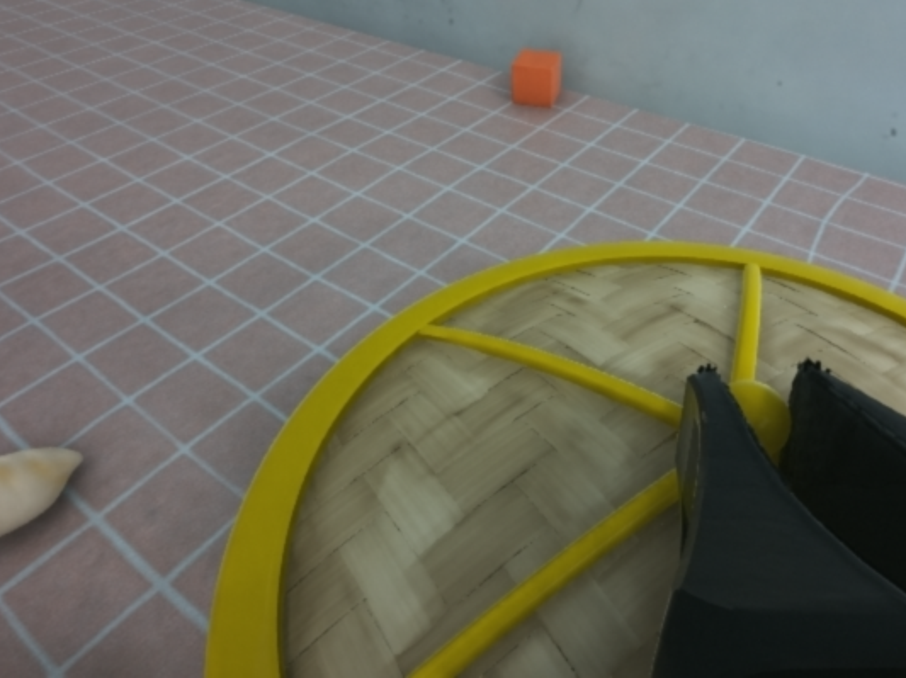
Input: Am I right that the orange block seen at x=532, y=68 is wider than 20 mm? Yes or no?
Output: Yes.
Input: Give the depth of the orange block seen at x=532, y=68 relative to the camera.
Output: 0.497 m.
